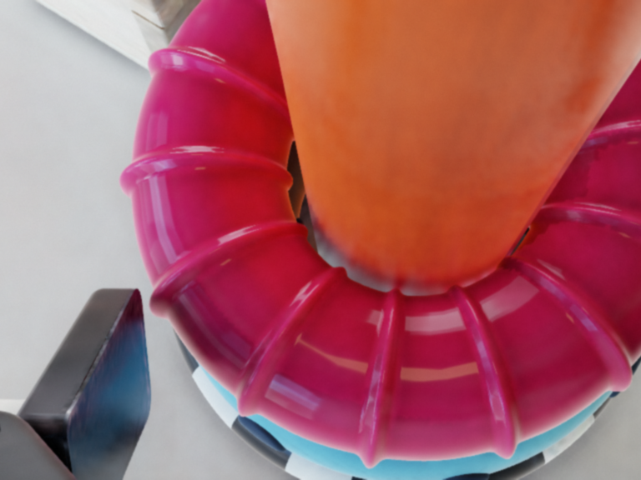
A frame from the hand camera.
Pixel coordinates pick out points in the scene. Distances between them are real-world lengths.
the point at 168,259–the point at 470,474 distance ... 2.6 in
depth diff the point at 8,181 - the point at 280,152 ... 2.9 in
est. distance the point at 213,167 to the pink ring @ 447,391 ... 1.9 in
